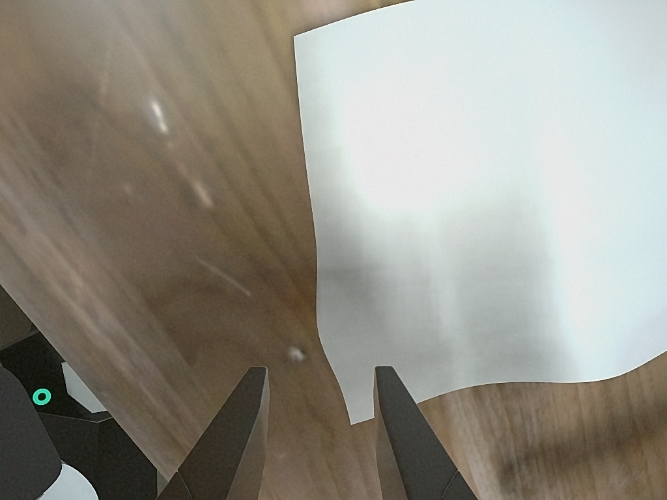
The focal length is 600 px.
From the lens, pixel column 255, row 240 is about 18.1 centimeters away.
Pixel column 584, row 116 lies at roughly 19.0 centimeters from the camera.
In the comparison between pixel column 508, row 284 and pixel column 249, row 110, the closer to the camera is pixel column 249, row 110.
